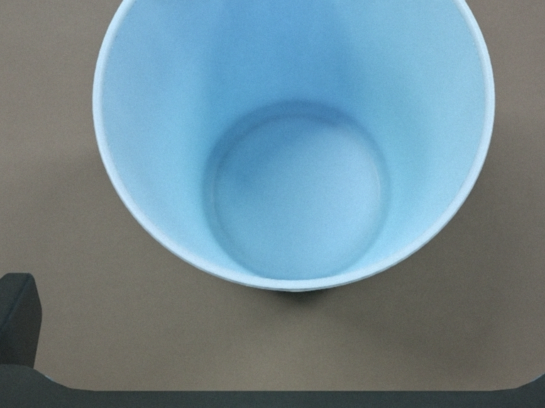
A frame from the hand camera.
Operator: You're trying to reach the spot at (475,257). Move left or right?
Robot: right
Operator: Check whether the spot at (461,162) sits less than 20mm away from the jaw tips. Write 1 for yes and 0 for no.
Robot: 0
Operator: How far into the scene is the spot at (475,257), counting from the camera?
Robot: approximately 239mm
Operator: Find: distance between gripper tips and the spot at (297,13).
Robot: approximately 82mm
